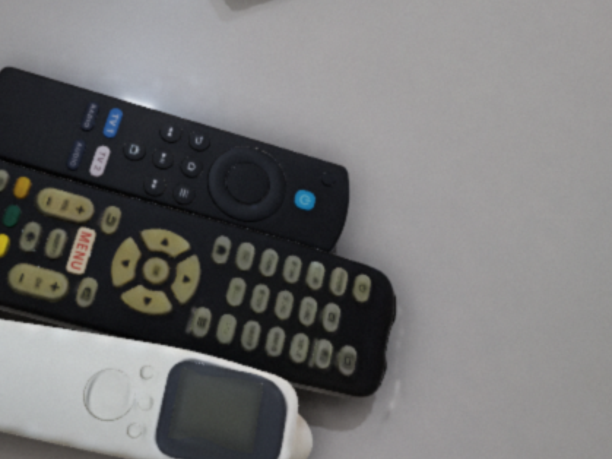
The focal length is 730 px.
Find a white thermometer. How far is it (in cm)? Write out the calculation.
Position in the image: (260, 436)
Edges: (85, 449), (107, 336)
Span in pixels = sqrt((107 - 85)^2 + (449 - 336)^2) = 115 px
Physical span ≈ 3.6 cm
Depth = focal length * physical span / span in pixels = 730 * 3.6 / 115 = 22.9 cm
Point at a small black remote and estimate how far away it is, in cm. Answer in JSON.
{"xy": [270, 202], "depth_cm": 27.6}
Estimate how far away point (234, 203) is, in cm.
27.3
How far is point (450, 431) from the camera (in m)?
0.278
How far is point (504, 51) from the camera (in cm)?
33.9
